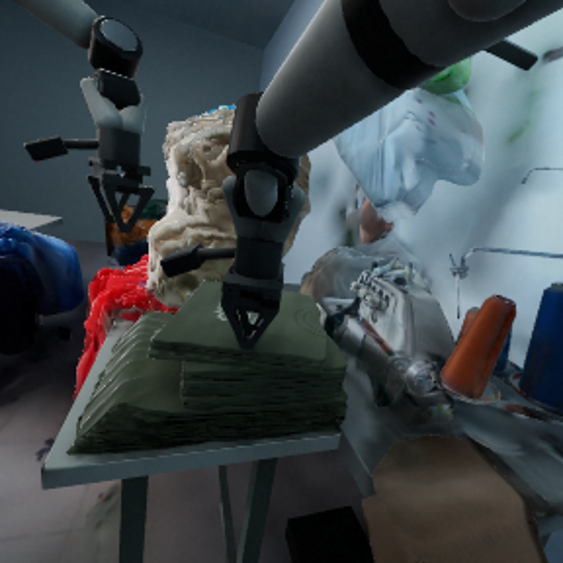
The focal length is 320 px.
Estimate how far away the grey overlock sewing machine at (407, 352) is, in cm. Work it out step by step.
Actual size: about 33.0 cm
Edge pixels: (357, 281), (453, 417)
Size in pixels = sqrt((453 - 357)^2 + (417 - 281)^2) = 166 px
Depth = focal length * actual size / size in pixels = 320 * 33.0 / 166 = 63.6 cm
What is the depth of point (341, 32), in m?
0.152
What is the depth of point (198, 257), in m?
0.380
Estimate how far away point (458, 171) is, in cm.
79.9
